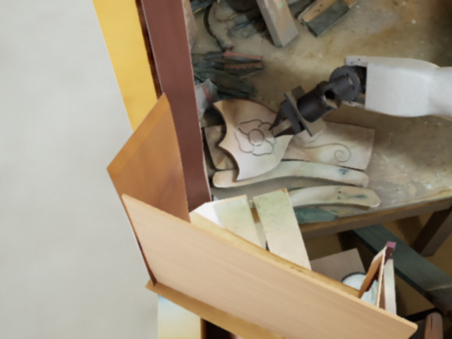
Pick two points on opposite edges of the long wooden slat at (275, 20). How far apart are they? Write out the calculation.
Real size: about 6.7 cm
Opposite edges: (266, 25), (291, 14)
Apparent size = sqrt((291 - 266)^2 + (25 - 14)^2) = 27 px
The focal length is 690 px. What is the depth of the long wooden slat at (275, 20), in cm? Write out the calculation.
Depth = focal length * real size / apparent size = 690 * 6.7 / 27 = 171.2 cm
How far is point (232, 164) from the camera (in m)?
1.537
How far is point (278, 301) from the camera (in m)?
0.985
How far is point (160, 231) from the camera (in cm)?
93.0
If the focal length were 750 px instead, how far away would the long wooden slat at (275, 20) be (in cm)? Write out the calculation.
Depth = focal length * real size / apparent size = 750 * 6.7 / 27 = 186.1 cm
